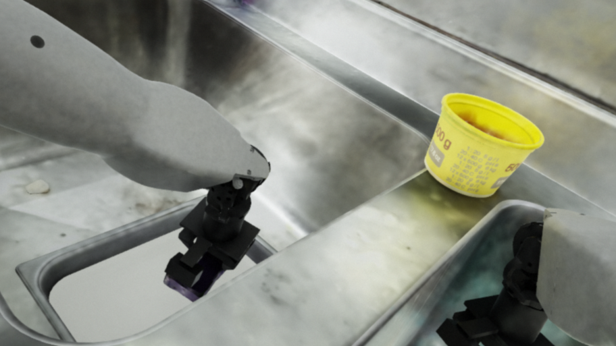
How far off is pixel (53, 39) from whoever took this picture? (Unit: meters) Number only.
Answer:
0.346
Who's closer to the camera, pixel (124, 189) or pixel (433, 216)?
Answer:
pixel (433, 216)
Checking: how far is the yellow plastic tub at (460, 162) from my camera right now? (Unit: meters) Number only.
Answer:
0.493
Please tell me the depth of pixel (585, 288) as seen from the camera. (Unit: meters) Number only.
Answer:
0.341
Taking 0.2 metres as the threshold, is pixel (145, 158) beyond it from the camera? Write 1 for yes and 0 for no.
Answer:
1
